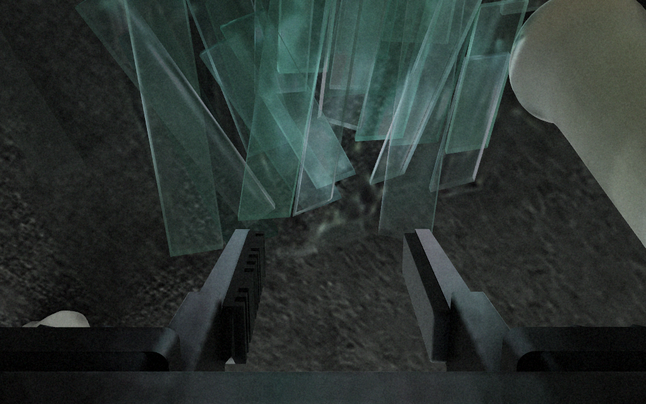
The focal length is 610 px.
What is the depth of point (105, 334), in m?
0.08
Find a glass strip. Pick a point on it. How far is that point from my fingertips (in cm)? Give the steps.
Where the fingertips would meet: pixel (332, 252), depth ≈ 15.6 cm
Glass strip: pixel (433, 46), depth ≈ 24.7 cm
Forward = object depth - fingertip depth = 24.7 - 15.6 = 9.1 cm
Right of the fingertips ≈ 4.2 cm
Down from the fingertips ≈ -7.5 cm
Total distance = sqrt(forward^2 + right^2 + down^2) = sqrt(9.1^2 + 4.2^2 + (-7.5)^2) = 12.5 cm
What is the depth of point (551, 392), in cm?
6.0
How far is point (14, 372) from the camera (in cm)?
6.4
